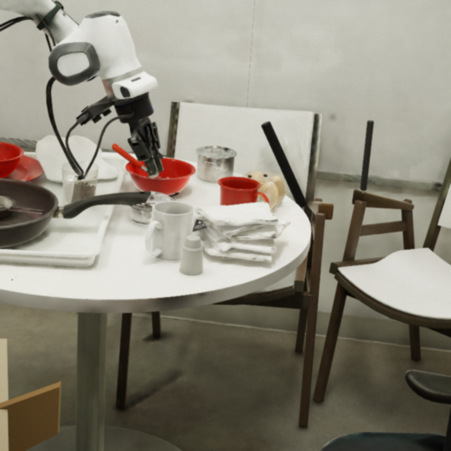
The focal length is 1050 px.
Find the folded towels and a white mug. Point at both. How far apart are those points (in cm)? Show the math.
Folded towels: at (226, 217), depth ≈ 208.6 cm
White mug: at (170, 234), depth ≈ 204.2 cm
Difference in the image plane ≈ 11.6 cm
Depth difference = 208.6 − 204.2 = 4.4 cm
Total distance = √(difference in the image plane² + depth difference²) = √(11.6² + 4.4²) = 12.4 cm
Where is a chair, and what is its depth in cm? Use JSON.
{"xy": [413, 288], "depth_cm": 287.2}
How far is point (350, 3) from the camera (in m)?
3.040
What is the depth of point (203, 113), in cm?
313.4
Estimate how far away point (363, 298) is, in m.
2.760
